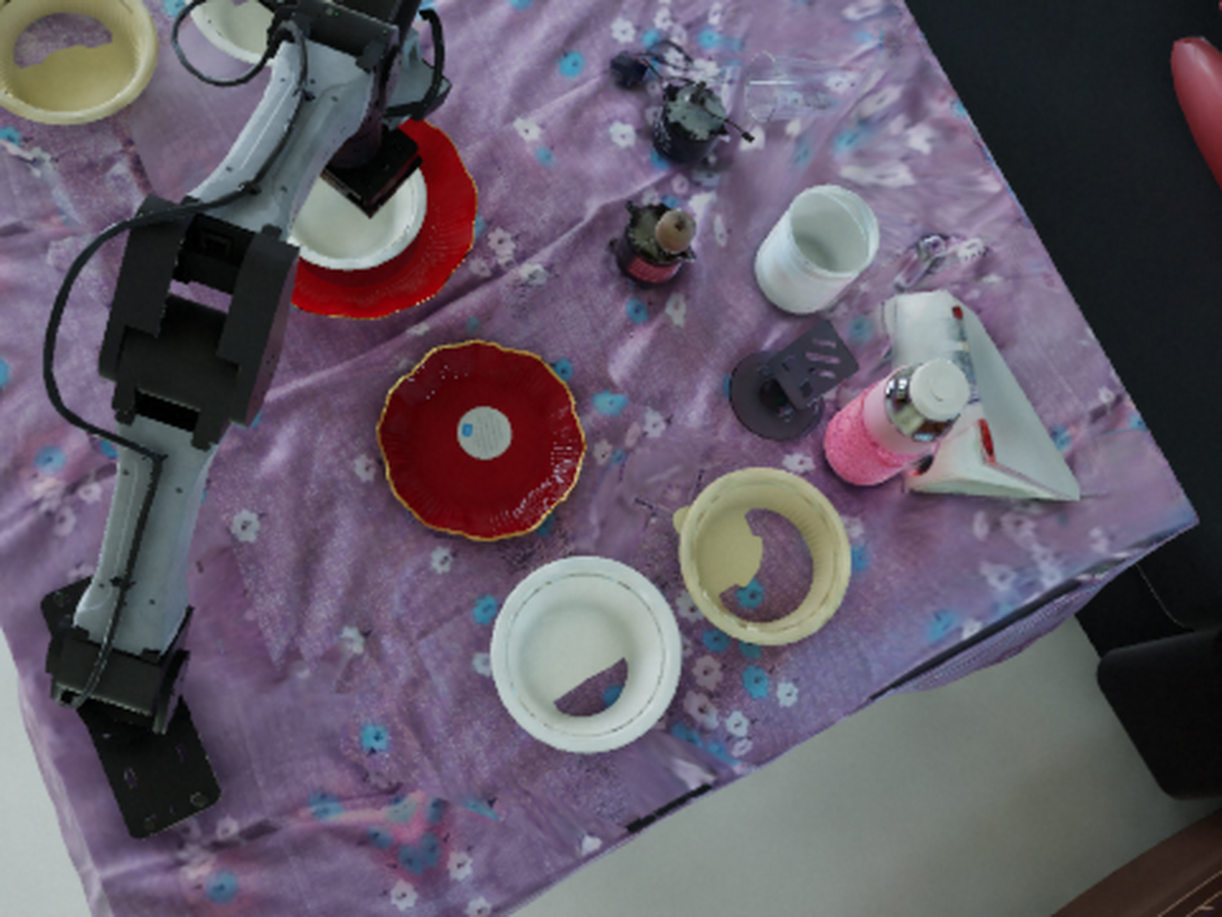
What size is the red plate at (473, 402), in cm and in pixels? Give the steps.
Actual span ≈ 17.4 cm
Endpoints: (408, 507), (556, 373)
Span in pixels = √((556 - 408)² + (507 - 373)²) = 200 px
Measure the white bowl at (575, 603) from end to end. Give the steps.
Actual span ≈ 15.4 cm
Endpoints: (585, 556), (585, 751)
Span in pixels = 751 - 556 = 195 px
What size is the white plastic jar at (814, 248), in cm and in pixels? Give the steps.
Actual span ≈ 12.8 cm
Endpoints: (767, 296), (863, 200)
Span in pixels = √((863 - 767)² + (296 - 200)²) = 136 px
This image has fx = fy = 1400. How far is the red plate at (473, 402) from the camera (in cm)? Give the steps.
Depth = focal length · actual span / span in pixels = 1400 · 17.4 / 200 = 121.8 cm
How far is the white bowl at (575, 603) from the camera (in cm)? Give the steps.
Depth = focal length · actual span / span in pixels = 1400 · 15.4 / 195 = 110.6 cm
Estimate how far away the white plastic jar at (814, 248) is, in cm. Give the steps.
Depth = focal length · actual span / span in pixels = 1400 · 12.8 / 136 = 131.8 cm
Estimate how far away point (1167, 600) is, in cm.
183.5
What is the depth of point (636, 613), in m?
1.18
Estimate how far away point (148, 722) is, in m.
1.00
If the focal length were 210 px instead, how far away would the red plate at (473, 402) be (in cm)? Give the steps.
Depth = focal length · actual span / span in pixels = 210 · 17.4 / 200 = 18.3 cm
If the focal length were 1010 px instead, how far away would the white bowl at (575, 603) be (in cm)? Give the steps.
Depth = focal length · actual span / span in pixels = 1010 · 15.4 / 195 = 79.8 cm
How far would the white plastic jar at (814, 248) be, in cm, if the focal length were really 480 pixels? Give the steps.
Depth = focal length · actual span / span in pixels = 480 · 12.8 / 136 = 45.2 cm
